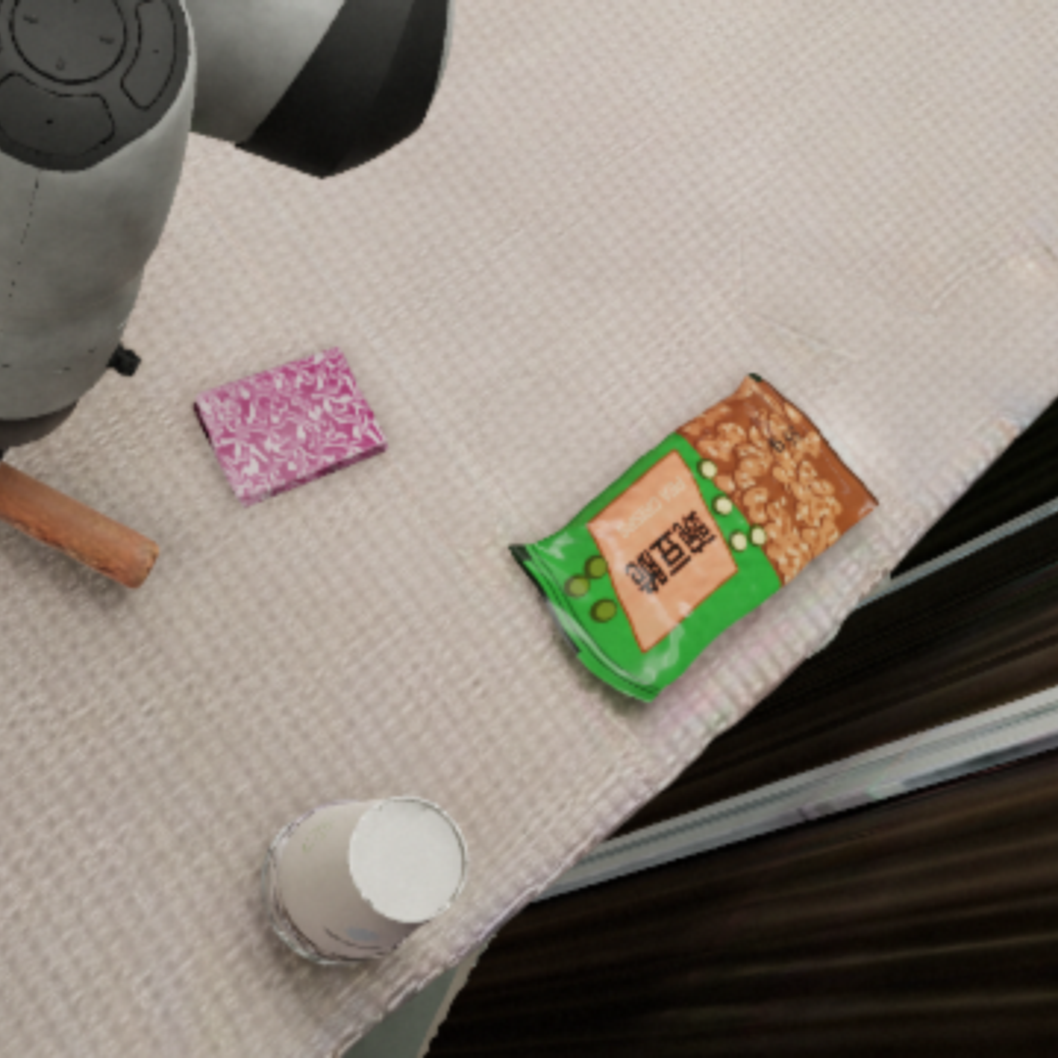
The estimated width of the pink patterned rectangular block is 2.3 inches.
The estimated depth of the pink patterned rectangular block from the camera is 33.1 inches.
